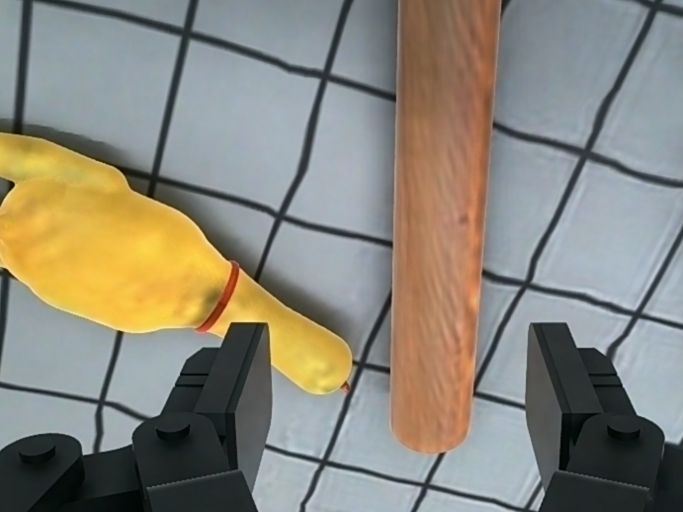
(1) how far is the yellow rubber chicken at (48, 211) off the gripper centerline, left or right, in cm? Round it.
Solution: left 9 cm
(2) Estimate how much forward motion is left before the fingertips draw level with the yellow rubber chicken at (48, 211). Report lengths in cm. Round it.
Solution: 8 cm
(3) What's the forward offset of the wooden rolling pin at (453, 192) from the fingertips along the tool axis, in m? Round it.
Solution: 0.08 m
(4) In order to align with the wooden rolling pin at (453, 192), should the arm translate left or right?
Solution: right
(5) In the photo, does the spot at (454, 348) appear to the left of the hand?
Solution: no
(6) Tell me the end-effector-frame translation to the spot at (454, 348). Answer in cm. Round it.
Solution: right 2 cm, down 4 cm and forward 9 cm
